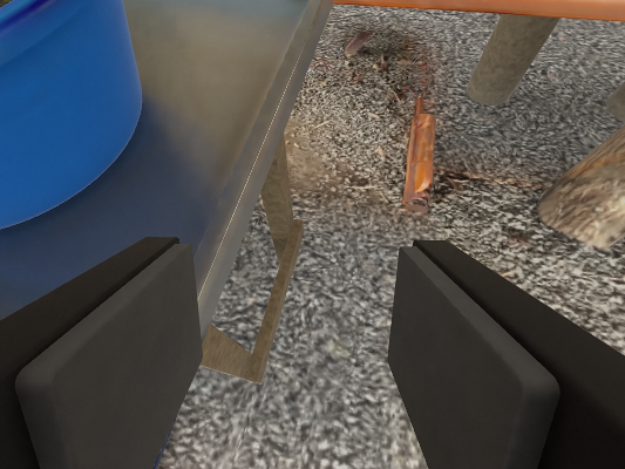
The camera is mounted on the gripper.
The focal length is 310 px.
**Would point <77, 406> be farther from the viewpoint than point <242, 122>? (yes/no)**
No

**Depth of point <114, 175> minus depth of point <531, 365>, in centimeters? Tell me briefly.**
Something like 22.3cm.

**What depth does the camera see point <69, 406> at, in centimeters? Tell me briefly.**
Around 2.8cm.

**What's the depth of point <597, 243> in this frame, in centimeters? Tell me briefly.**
Roughly 100.2cm from the viewpoint.

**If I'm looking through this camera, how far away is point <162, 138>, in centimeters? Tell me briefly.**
About 27.1cm from the camera.

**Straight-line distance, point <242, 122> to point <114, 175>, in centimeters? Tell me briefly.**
They're about 11.7cm apart.

